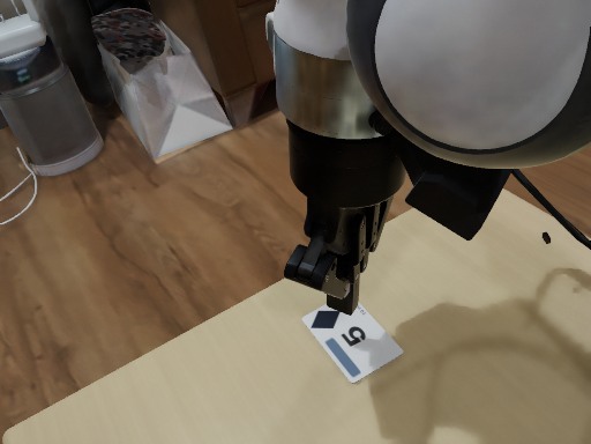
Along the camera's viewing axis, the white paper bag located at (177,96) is 68.1 inches out.
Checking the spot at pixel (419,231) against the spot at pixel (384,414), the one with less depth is the spot at pixel (384,414).
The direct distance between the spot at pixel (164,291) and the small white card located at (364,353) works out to 34.5 inches.
